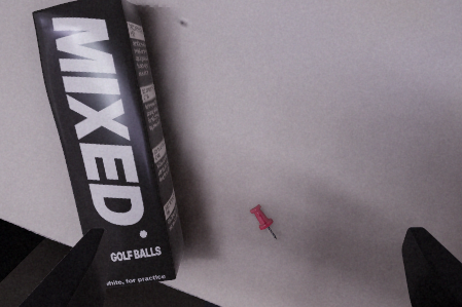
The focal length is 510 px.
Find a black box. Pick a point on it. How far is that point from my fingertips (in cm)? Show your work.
Where the fingertips would meet: at (256, 239), depth ≈ 15.0 cm
Black box: at (105, 190), depth ≈ 24.1 cm
Forward = object depth - fingertip depth = 24.1 - 15.0 = 9.1 cm
Right of the fingertips ≈ -6.7 cm
Down from the fingertips ≈ -1.4 cm
Distance = sqrt(forward^2 + right^2 + down^2) = sqrt(9.1^2 + (-6.7)^2 + (-1.4)^2) = 11.4 cm
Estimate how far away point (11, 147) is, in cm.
27.9
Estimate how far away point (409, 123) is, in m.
0.273
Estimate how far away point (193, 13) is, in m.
0.257
